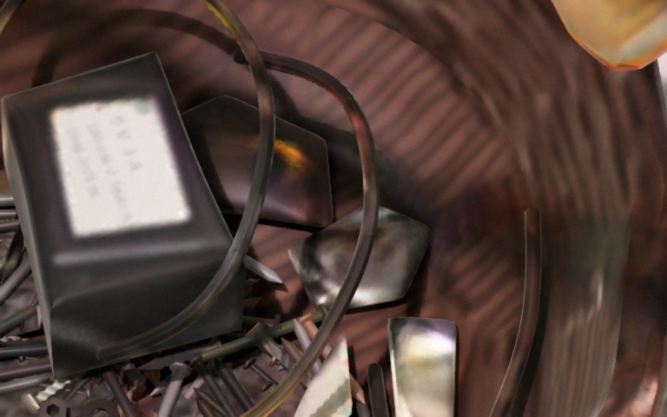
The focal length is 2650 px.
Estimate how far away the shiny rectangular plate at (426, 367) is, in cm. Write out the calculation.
True size ≈ 1.4 cm
Opposite edges: (390, 367), (454, 367)
Size in pixels = 454 - 390 = 64 px
Distance from the camera = focal length · true size / size in pixels = 2650 · 1.4 / 64 = 58.0 cm
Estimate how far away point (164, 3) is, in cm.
60.9
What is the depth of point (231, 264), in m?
0.534
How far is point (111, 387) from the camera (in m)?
0.564
